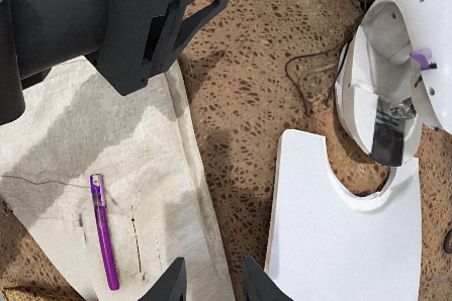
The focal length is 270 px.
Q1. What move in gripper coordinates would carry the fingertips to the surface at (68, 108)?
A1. left: 0.179 m; up: 0.029 m; forward: 0.218 m

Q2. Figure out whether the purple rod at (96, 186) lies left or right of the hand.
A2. left

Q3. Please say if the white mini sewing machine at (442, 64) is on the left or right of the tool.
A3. right

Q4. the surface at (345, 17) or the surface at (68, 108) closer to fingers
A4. the surface at (68, 108)

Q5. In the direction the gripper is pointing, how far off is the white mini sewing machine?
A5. about 0.071 m

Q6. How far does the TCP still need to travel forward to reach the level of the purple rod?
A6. about 0.163 m

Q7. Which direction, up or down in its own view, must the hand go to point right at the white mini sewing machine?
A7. up

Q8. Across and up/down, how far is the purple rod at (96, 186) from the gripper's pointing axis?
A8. left: 0.127 m; down: 0.048 m

